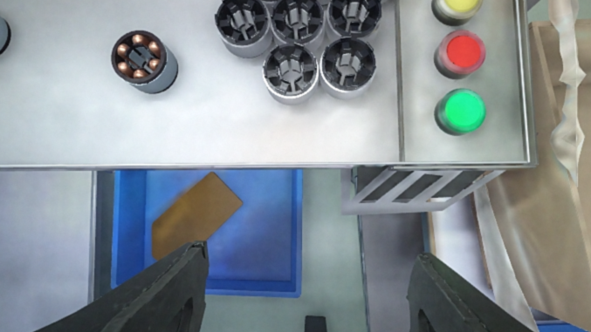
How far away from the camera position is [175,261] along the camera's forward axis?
0.082 meters

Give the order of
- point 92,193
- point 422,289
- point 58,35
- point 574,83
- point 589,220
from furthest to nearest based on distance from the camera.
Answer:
1. point 92,193
2. point 589,220
3. point 58,35
4. point 574,83
5. point 422,289

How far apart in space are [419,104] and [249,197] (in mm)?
850

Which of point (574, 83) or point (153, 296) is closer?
point (153, 296)

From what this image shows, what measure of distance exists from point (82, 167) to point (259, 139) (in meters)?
0.118

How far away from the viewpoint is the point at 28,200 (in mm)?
962

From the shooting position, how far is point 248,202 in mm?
1053

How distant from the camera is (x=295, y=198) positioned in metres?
0.951

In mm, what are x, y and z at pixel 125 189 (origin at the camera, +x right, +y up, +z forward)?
(-446, -61, 956)

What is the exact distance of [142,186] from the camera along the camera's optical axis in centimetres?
105.1

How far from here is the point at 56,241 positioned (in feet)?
3.107

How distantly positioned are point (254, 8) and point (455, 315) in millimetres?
225

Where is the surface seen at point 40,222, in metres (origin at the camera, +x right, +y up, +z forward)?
(-0.665, -0.148, 0.954)

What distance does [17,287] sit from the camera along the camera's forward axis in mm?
938

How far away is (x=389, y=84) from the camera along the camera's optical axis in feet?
0.811
